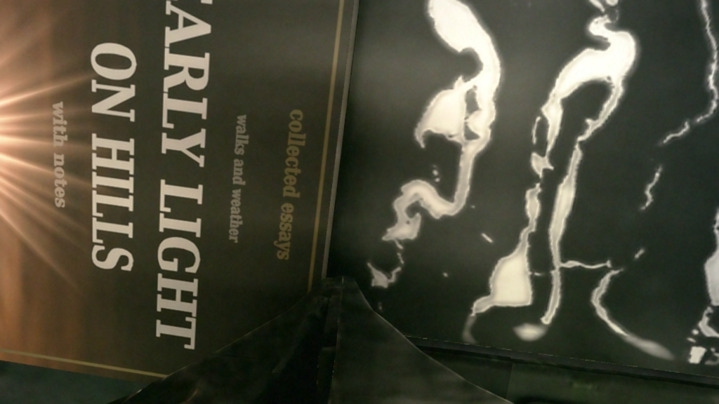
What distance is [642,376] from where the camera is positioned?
0.12 meters

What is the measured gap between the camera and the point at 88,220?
0.320ft

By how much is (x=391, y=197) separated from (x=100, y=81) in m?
0.09

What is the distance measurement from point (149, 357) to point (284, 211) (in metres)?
0.07

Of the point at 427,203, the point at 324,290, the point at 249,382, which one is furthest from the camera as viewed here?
the point at 427,203

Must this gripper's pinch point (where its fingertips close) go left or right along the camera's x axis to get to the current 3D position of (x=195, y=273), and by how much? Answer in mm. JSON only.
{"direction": "left", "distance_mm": 44}

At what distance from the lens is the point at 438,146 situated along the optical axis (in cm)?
10.4

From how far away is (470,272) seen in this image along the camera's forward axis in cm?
11.0

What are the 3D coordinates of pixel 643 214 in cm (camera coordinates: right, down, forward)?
(9.4, 0.4, 10.4)

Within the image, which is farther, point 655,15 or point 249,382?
point 655,15

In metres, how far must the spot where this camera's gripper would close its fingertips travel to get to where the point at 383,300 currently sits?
0.02

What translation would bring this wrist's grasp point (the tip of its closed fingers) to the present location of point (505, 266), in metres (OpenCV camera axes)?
(0.057, -0.001, 0.006)

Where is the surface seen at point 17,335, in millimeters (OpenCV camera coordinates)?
(-114, 44, 105)

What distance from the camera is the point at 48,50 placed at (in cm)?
9.0

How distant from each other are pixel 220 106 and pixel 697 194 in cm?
15.1

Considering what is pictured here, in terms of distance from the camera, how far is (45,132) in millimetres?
94

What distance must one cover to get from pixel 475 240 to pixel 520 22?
0.229 feet

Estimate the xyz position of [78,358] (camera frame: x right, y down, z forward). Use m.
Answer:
(-0.093, 0.052, 0.105)

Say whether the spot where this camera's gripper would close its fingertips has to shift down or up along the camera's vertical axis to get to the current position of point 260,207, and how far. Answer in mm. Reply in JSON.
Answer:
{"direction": "up", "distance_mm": 21}

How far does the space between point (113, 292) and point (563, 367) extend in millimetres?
159

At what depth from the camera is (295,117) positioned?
0.09 meters

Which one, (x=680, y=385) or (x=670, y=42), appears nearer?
(x=670, y=42)

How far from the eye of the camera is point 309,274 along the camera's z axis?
0.10m

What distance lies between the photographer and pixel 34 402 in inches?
5.24

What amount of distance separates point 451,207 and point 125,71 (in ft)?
0.35

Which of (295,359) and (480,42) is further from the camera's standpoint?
(480,42)

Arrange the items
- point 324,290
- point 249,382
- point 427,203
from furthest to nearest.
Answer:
point 427,203 > point 324,290 > point 249,382
